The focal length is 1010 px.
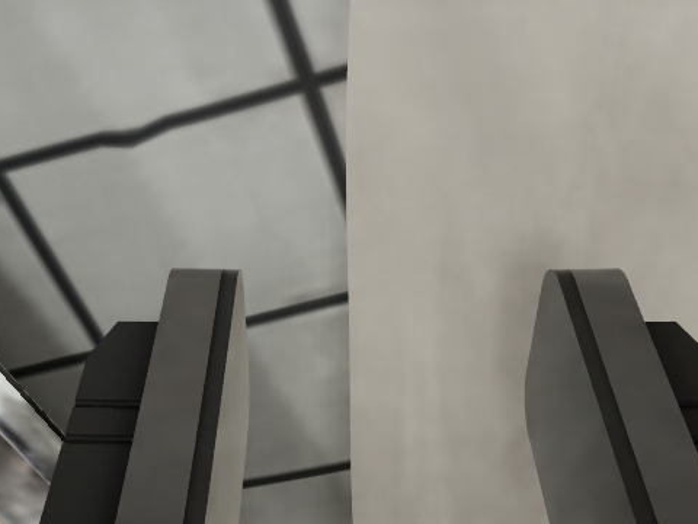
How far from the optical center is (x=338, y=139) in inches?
5.53

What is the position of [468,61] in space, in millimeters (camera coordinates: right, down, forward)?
(16, -26, 133)

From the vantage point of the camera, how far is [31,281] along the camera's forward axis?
157 mm

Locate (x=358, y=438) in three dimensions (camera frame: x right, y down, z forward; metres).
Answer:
(0.002, 0.029, 0.166)

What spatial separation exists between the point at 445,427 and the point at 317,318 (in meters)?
0.03

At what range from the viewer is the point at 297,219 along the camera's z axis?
149 mm

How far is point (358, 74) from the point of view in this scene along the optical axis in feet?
0.44

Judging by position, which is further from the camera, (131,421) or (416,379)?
(416,379)

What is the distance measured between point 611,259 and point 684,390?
65 mm

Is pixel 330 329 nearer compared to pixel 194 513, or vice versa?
pixel 194 513

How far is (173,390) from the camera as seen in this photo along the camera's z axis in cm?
8.4

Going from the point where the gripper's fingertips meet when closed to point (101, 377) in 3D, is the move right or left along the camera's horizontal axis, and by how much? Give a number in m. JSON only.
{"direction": "left", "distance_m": 0.027}

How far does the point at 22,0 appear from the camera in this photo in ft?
0.42

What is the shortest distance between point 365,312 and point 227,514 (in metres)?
0.07

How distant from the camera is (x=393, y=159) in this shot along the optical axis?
0.14m

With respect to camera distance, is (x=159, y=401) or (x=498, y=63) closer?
(x=159, y=401)

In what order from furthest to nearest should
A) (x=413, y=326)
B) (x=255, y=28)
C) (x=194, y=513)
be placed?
(x=413, y=326)
(x=255, y=28)
(x=194, y=513)

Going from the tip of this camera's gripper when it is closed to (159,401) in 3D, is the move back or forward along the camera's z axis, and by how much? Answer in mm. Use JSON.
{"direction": "back", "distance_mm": 18}

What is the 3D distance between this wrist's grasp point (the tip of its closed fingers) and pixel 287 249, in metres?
0.05

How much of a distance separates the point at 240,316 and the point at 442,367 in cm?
6.9

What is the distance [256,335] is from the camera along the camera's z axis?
0.16 meters

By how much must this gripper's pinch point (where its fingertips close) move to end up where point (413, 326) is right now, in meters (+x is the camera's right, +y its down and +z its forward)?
(0.006, -0.001, 0.056)

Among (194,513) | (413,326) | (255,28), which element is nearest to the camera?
(194,513)

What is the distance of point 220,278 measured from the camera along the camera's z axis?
3.77 inches

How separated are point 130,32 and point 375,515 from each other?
0.09 meters

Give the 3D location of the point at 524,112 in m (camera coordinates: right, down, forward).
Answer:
(0.024, -0.020, 0.138)
